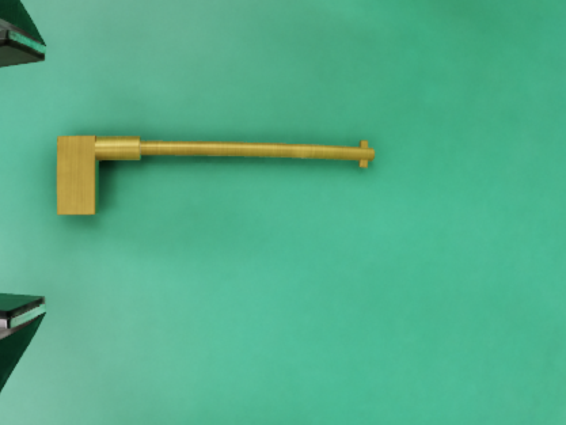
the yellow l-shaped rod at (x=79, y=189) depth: 19.7 centimeters
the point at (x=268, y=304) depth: 22.5 centimeters
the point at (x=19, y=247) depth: 20.3 centimeters
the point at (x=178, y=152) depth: 20.7 centimeters
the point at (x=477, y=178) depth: 24.1 centimeters
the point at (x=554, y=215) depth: 25.2 centimeters
